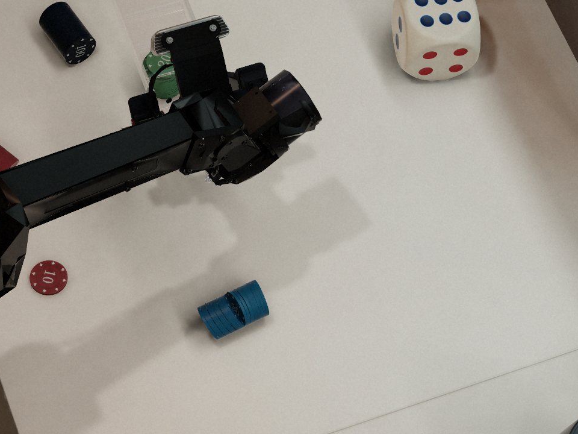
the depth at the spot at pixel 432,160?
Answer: 2.2m.
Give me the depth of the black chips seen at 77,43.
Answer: 2.2m.
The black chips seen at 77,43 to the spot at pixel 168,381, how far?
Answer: 0.4m.
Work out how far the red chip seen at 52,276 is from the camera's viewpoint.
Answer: 2.1m.
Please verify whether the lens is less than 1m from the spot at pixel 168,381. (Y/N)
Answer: N.
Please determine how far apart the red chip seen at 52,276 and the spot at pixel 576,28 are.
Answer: 0.6m.
